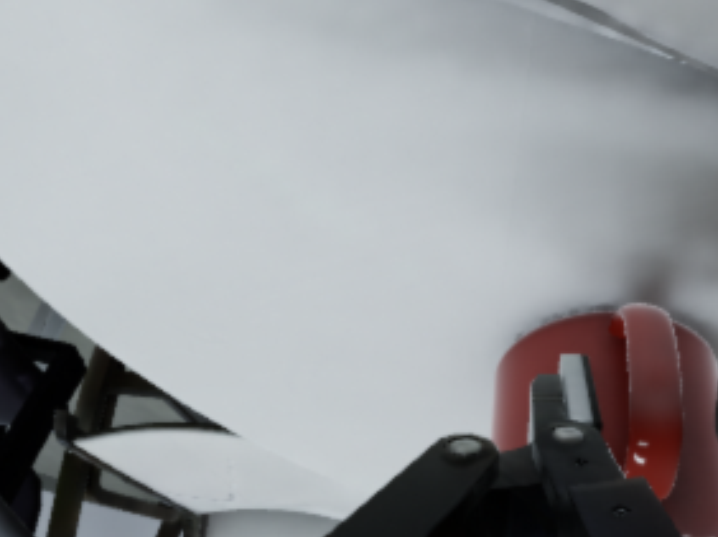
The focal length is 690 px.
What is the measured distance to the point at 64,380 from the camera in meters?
1.019

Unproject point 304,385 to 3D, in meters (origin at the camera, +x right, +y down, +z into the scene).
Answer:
(-0.023, 0.047, 0.278)

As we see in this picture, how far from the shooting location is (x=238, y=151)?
18.3 centimetres

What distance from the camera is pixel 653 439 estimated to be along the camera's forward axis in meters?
0.142

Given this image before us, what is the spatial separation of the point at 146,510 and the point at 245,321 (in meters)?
0.928

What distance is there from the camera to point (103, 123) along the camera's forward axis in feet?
0.606

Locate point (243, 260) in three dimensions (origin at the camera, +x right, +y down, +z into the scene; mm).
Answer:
(-38, -2, 220)

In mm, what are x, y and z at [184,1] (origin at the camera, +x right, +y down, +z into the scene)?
(-43, -61, 149)

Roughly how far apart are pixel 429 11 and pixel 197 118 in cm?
7.0

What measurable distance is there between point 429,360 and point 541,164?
10.2cm

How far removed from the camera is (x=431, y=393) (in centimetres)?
26.5

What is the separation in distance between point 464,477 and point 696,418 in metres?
0.107

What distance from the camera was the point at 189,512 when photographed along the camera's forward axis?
1147mm

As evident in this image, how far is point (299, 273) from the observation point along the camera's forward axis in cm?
22.0

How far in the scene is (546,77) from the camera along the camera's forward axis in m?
0.146

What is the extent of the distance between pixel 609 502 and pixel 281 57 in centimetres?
12.0

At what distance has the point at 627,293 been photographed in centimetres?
19.8
